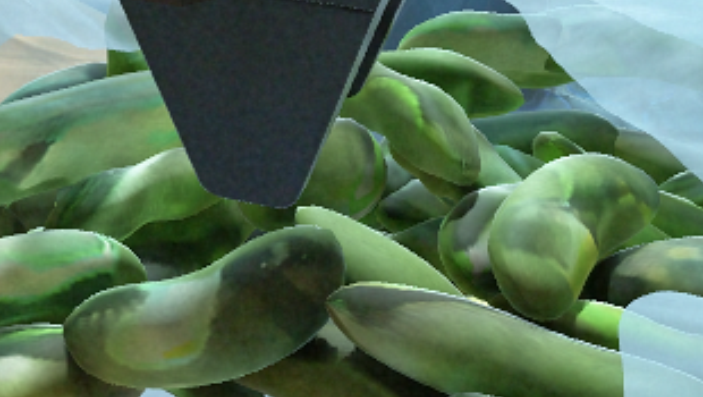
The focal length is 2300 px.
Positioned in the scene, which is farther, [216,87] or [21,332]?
[21,332]

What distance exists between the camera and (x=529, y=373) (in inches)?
10.67

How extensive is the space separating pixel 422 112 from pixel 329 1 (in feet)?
0.272

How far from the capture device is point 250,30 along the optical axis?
0.229 m

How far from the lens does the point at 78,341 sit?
0.283m

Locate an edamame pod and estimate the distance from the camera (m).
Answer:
[282, 275], 0.273 m

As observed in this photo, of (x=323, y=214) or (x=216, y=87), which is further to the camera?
(x=323, y=214)

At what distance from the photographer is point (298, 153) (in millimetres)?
243

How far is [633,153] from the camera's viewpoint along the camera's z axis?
0.414 metres

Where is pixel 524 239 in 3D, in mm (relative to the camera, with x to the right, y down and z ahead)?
(21, 5, 282)

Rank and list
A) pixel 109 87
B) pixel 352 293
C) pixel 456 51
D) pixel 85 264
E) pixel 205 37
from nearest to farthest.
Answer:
pixel 205 37, pixel 352 293, pixel 85 264, pixel 109 87, pixel 456 51

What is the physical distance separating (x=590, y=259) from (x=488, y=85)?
0.162 feet

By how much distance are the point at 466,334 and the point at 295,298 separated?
21 millimetres

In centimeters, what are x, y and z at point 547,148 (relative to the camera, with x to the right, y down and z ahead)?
(3.2, -0.8, 38.2)

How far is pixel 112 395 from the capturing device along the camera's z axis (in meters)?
0.287

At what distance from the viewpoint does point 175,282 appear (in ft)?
0.920

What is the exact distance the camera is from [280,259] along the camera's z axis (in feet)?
0.896

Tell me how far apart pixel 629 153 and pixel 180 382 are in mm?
156
